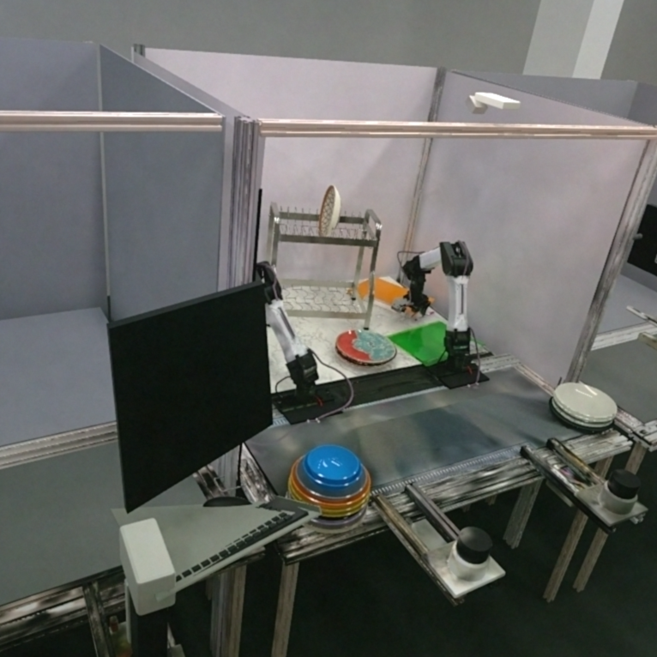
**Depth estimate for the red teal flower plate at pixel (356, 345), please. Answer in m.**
2.39 meters.

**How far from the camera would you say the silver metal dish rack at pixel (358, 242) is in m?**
2.40 meters.

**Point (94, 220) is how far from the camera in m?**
2.32 meters.

